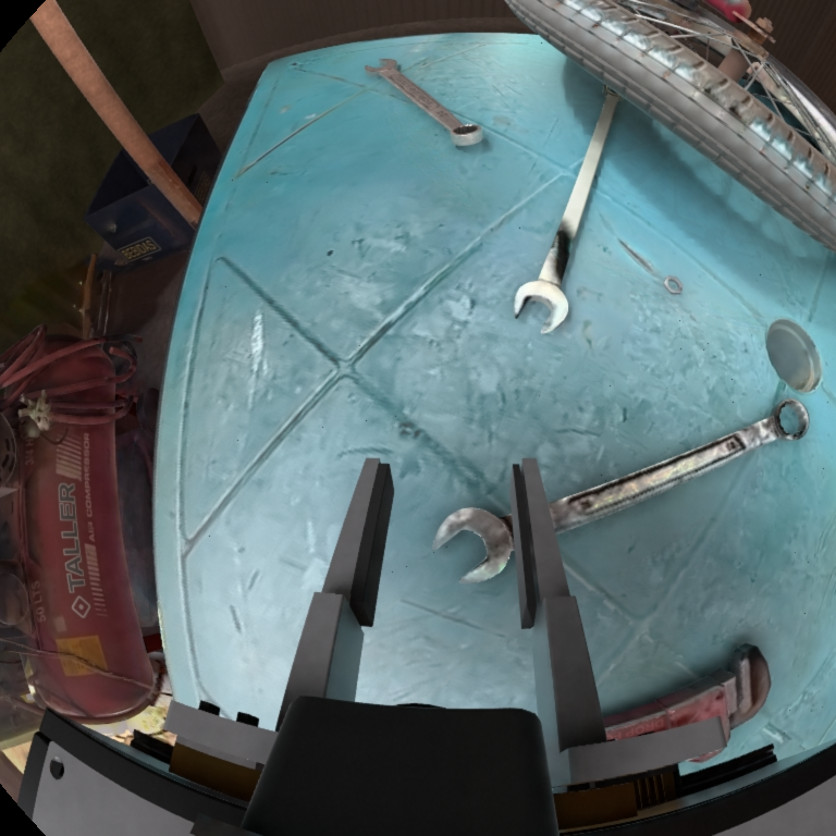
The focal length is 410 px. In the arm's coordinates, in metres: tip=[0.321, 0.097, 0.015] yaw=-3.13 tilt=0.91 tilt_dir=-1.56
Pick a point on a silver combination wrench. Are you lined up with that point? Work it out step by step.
Silver combination wrench: at (698, 462)
Spot straight below the gripper: (456, 494)
Gap right in the image ≈ 0.115 m
Gap up in the image ≈ 0.011 m
Image right, in the arm's axes = (cos(yaw), sin(yaw)) = (cos(-3.13), sin(-3.13)) = (-1.000, -0.012)
Image up, in the arm's axes = (-sin(yaw), cos(yaw)) = (0.012, -1.000)
Move = gap right × image right + gap up × image up = 0.115 × (-1.000, -0.012) + 0.011 × (0.012, -1.000) = (-0.115, -0.012) m
Goal = tip + move = (0.321, 0.097) + (-0.115, -0.012) = (0.206, 0.085) m
Length of the move = √((-0.115)² + (-0.012)²) = 0.116 m
Lined up (within 0.02 m)? 0.116 ≥ 0.02, so no
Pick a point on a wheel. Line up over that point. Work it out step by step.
Wheel: at (717, 120)
Spot straight below the gripper: (456, 494)
Gap right in the image ≈ 0.122 m
Gap up in the image ≈ 0.155 m
Image right, in the arm's axes = (cos(yaw), sin(yaw)) = (cos(-3.13), sin(-3.13)) = (-1.000, -0.012)
Image up, in the arm's axes = (-sin(yaw), cos(yaw)) = (0.012, -1.000)
Move = gap right × image right + gap up × image up = 0.122 × (-1.000, -0.012) + 0.155 × (0.012, -1.000) = (-0.120, -0.156) m
Goal = tip + move = (0.321, 0.097) + (-0.120, -0.156) = (0.201, -0.059) m
Length of the move = √((-0.120)² + (-0.156)²) = 0.197 m
Lined up before the move (within 0.02 m)? 0.197 ≥ 0.02, so no
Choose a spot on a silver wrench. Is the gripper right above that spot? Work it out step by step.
Silver wrench: at (566, 233)
Spot straight below the gripper: (456, 494)
Gap right in the image ≈ 0.060 m
Gap up in the image ≈ 0.140 m
Image right, in the arm's axes = (cos(yaw), sin(yaw)) = (cos(-3.13), sin(-3.13)) = (-1.000, -0.012)
Image up, in the arm's axes = (-sin(yaw), cos(yaw)) = (0.012, -1.000)
Move = gap right × image right + gap up × image up = 0.060 × (-1.000, -0.012) + 0.140 × (0.012, -1.000) = (-0.058, -0.141) m
Goal = tip + move = (0.321, 0.097) + (-0.058, -0.141) = (0.263, -0.044) m
Length of the move = √((-0.058)² + (-0.141)²) = 0.152 m
Lined up (within 0.02 m)? 0.152 ≥ 0.02, so no
